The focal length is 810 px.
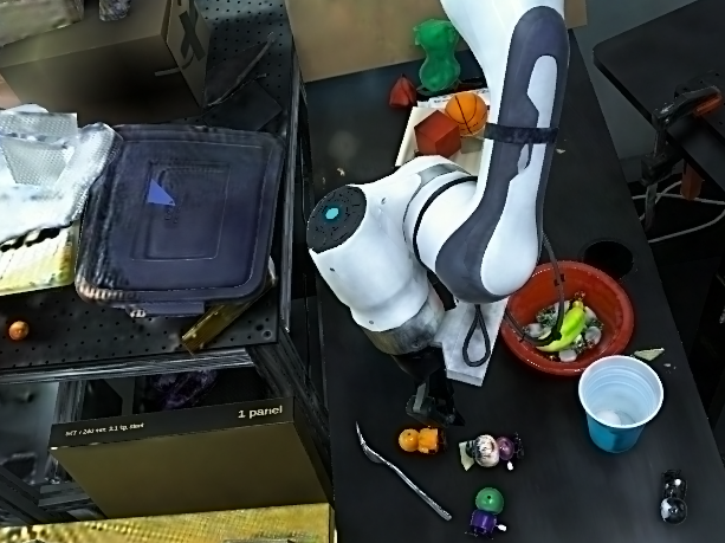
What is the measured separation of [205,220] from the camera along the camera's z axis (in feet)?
3.967

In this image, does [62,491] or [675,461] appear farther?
[62,491]

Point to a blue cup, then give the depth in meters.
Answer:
(621, 389), 1.023 meters

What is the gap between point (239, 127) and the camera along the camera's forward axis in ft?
4.458

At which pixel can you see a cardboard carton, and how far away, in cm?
(151, 56), 129.1 cm

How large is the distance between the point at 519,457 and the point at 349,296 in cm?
39.1

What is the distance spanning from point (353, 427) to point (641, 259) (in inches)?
19.21

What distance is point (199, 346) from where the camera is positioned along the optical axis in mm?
1133

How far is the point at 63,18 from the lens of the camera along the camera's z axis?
4.301 feet

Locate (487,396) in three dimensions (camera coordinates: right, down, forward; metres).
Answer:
(0.172, 0.173, 1.109)

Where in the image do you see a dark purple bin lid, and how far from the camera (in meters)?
[117,256], 1.154 meters

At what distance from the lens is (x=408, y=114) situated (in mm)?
1453

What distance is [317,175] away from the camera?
1.408 m

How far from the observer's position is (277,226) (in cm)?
124.5

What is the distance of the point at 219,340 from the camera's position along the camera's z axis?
114.8 cm

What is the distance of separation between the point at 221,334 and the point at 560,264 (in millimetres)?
489

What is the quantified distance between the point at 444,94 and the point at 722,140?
534 mm

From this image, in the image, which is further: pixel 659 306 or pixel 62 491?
pixel 62 491

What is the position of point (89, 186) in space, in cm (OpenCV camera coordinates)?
(-40.0, -12.3, 120.6)

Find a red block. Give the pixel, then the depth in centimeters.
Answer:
(428, 130), 116.0 centimeters
